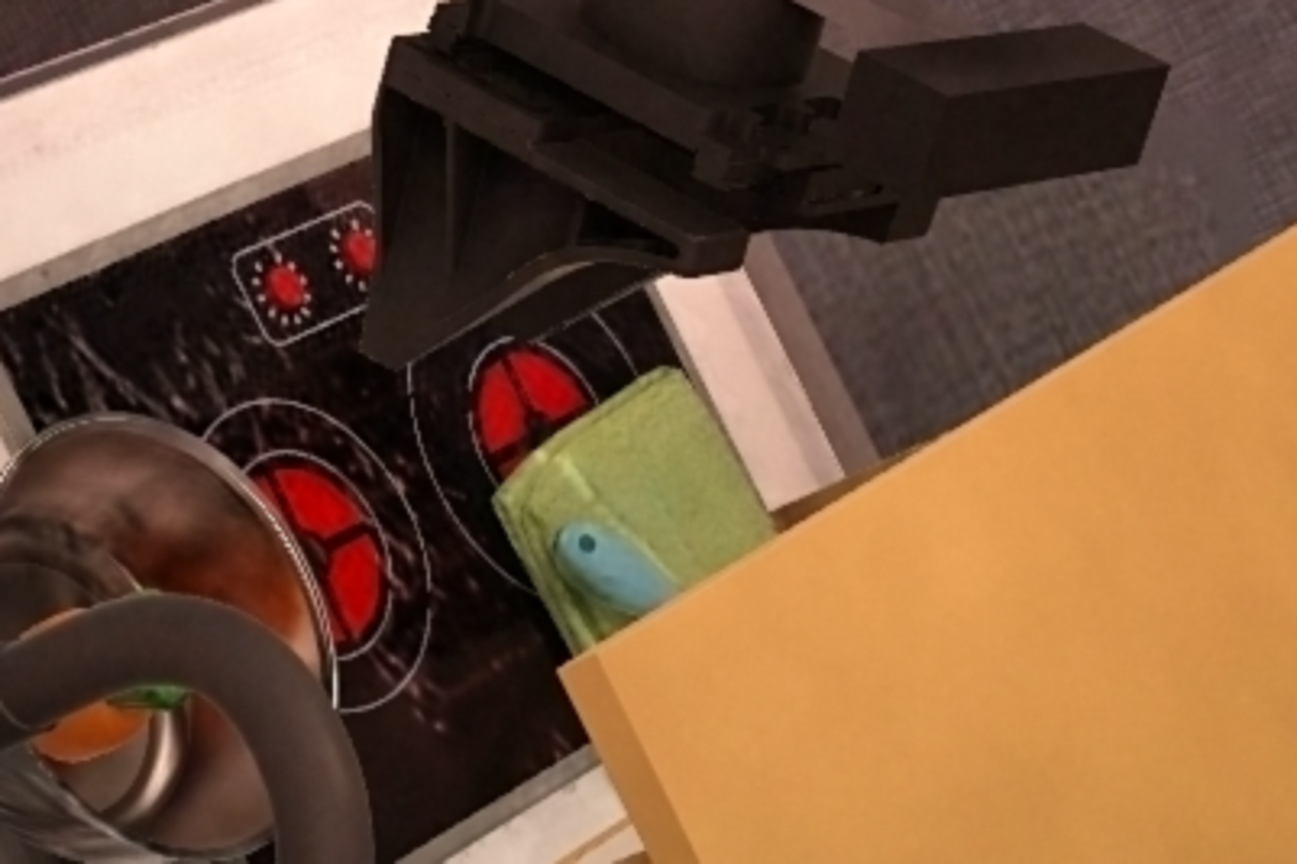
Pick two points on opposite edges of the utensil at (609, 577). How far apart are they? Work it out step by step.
Real size ~ 2.0 cm
Edges: (595, 601), (631, 543)
Apparent size = sqrt((631 - 595)**2 + (601 - 543)**2) = 68 px
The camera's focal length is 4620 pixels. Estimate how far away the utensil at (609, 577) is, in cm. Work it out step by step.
Distance = focal length * real size / apparent size = 4620 * 2.0 / 68 = 135.9 cm
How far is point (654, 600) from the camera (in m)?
1.349
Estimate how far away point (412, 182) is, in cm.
110.1
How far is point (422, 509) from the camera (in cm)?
132.1
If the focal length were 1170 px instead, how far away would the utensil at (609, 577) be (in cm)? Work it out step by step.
Distance = focal length * real size / apparent size = 1170 * 2.0 / 68 = 34.4 cm
